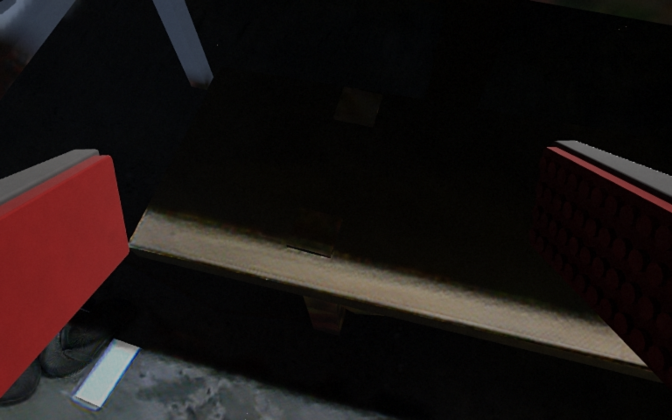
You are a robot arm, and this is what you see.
sideways move needed to align with the spot at pixel (602,344)? Roughly is fine.
10 inches to the right
How big is the gap between the gripper tips and the spot at pixel (511,215)? Roughly is fine.
17 inches
Forward gap along the gripper's pointing direction between gripper tips and the spot at pixel (602,344)? Roughly is fine.
10 inches
Using the camera on the wrist, should the hand be nudged up or down to point right at the spot at pixel (198,269)?
down
what's the forward distance to the spot at pixel (198,269) from the fingertips along the gripper's pointing direction
Roughly is fine.
14 inches
